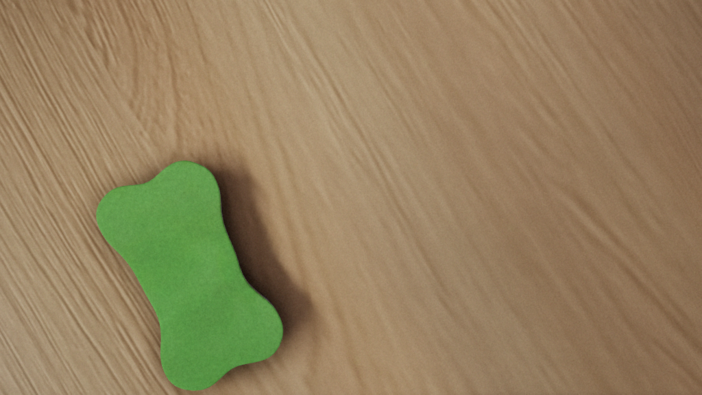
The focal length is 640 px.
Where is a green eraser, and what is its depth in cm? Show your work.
Position in the image: (139, 223)
Opposite edges: (148, 181), (232, 368)
Span in the image = √((232 − 148)² + (368 − 181)²) = 205 px
Physical span ≈ 6.5 cm
Distance from the camera = focal length × physical span / span in the image = 640 × 6.5 / 205 = 20.3 cm
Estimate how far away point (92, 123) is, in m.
0.223
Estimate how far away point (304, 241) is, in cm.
23.1
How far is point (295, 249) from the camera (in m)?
0.230
